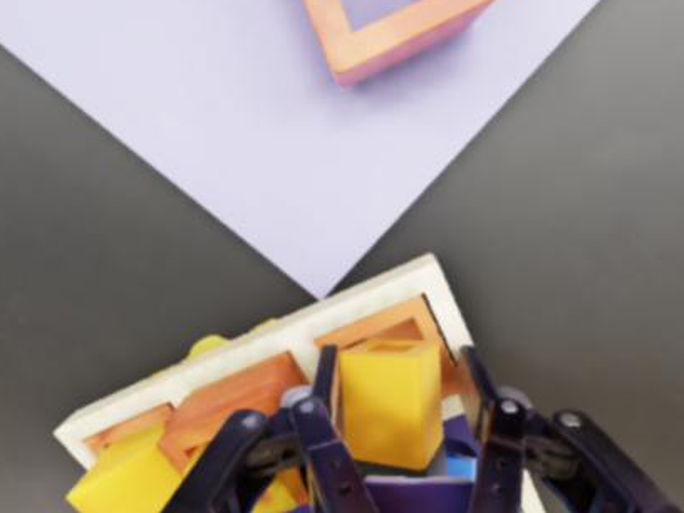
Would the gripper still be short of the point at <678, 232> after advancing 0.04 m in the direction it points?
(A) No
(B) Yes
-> (A)
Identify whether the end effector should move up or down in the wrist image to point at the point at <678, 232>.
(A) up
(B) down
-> (A)
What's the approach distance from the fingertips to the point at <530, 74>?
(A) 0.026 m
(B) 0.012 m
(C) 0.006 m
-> (A)
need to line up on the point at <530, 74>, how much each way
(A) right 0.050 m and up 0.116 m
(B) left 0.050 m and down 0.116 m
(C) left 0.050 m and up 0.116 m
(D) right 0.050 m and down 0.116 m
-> (A)
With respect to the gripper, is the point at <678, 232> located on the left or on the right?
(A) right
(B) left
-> (A)
